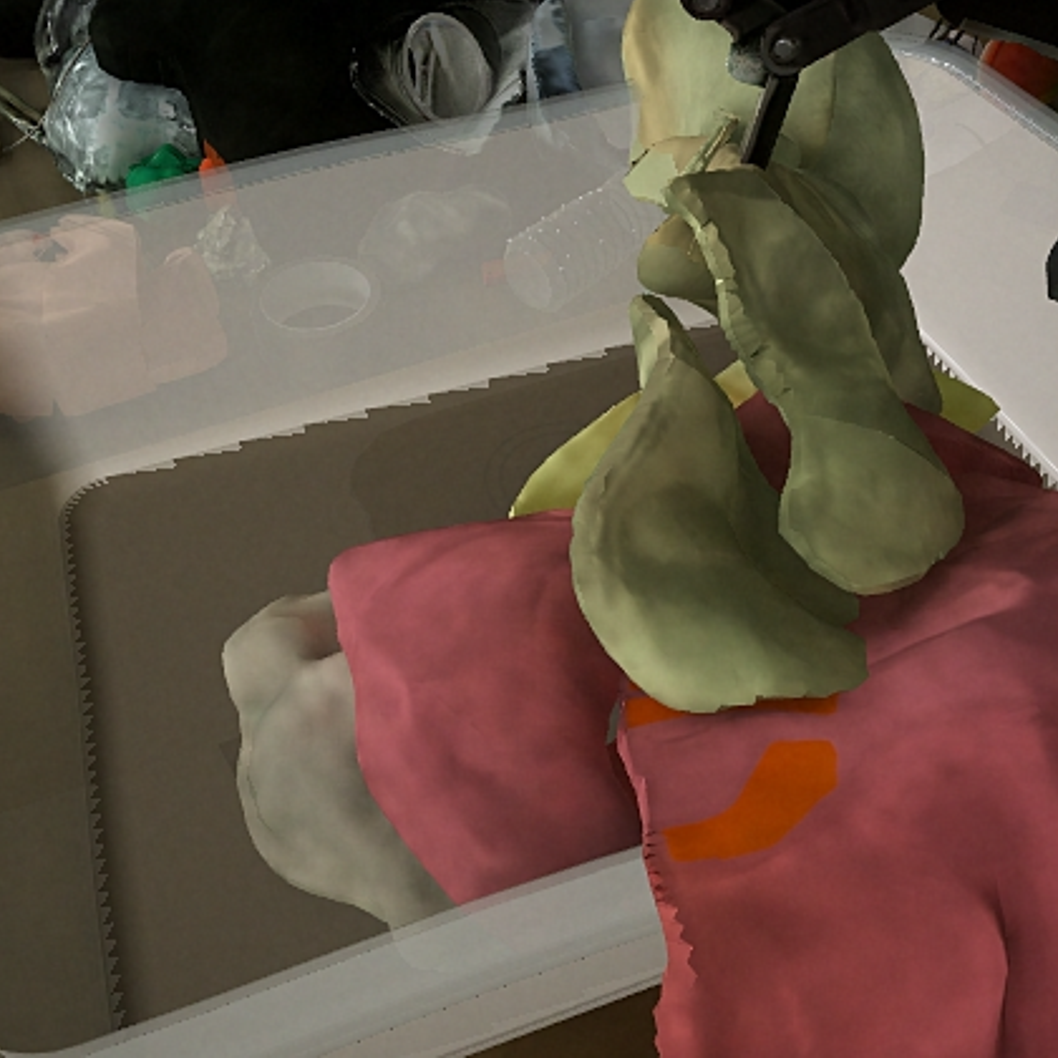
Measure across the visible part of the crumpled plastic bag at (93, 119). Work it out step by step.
True size ≈ 12.4 cm
Edges: (45, 134), (181, 93)
Size in pixels = √((181 − 45)² + (134 − 93)²) = 142 px
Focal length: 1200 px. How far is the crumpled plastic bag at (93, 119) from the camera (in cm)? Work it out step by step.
Depth = focal length × true size ÷ size in pixels = 1200 × 12.4 ÷ 142 = 104.8 cm
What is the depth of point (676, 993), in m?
0.20
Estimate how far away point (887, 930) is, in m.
0.20
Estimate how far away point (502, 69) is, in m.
1.03
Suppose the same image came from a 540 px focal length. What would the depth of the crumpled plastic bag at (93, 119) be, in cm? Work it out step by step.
Depth = focal length × true size ÷ size in pixels = 540 × 12.4 ÷ 142 = 47.2 cm
